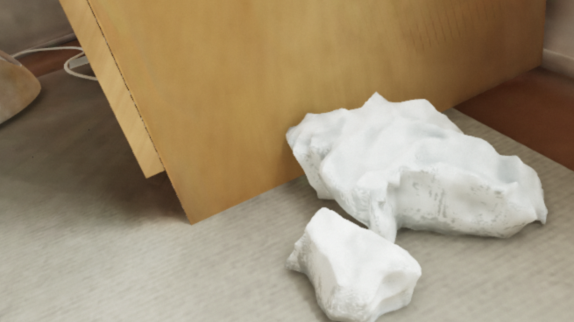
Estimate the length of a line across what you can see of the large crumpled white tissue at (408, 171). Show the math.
Actual size ≈ 18.7 cm
Edges: (315, 113), (511, 235)
Size in the image = √((511 − 315)² + (235 − 113)²) = 231 px
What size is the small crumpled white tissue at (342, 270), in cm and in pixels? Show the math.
Actual size ≈ 9.2 cm
Edges: (294, 243), (406, 306)
Size in the image = √((406 − 294)² + (306 − 243)²) = 129 px
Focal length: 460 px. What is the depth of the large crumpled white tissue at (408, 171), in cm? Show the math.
Distance = focal length × actual size ÷ size in the image = 460 × 18.7 ÷ 231 = 37.2 cm
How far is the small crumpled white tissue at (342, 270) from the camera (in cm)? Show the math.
Distance = focal length × actual size ÷ size in the image = 460 × 9.2 ÷ 129 = 32.8 cm
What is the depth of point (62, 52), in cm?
110.6
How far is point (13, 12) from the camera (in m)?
1.106
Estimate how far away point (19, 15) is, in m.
1.113
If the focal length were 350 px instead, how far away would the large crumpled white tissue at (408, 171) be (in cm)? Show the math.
Distance = focal length × actual size ÷ size in the image = 350 × 18.7 ÷ 231 = 28.3 cm
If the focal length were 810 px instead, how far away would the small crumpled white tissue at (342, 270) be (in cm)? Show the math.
Distance = focal length × actual size ÷ size in the image = 810 × 9.2 ÷ 129 = 57.8 cm
